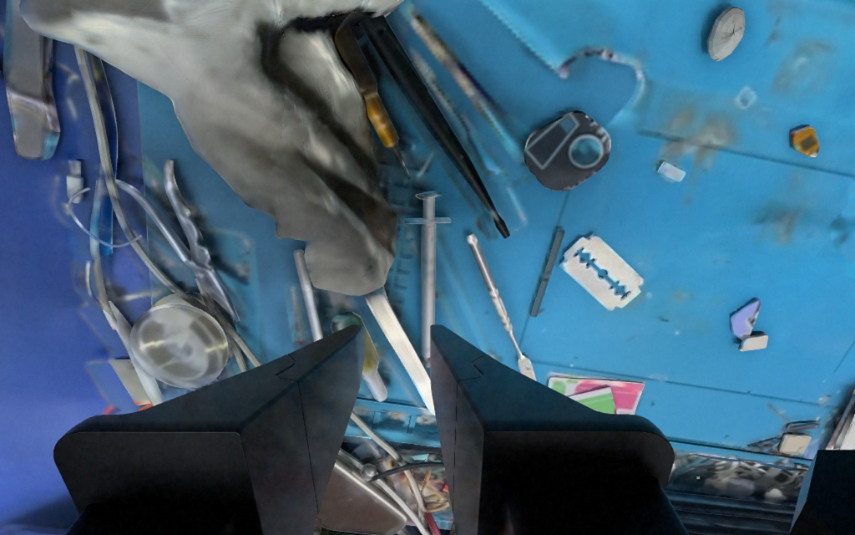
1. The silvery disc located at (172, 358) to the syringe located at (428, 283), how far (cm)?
About 12.6 centimeters.
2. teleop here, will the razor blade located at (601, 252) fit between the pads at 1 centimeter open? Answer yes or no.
No.
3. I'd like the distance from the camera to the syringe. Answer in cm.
About 20.1 centimeters.
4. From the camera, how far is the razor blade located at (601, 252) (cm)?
About 20.1 centimeters.
